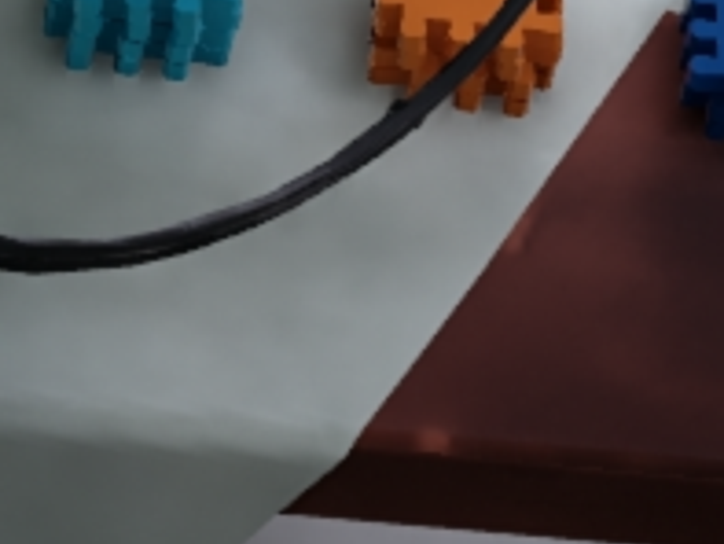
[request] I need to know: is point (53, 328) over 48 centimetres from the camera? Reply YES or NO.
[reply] YES
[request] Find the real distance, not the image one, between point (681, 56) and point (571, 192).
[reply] Roughly 5.5 centimetres.
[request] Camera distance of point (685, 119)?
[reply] Close to 112.9 centimetres.
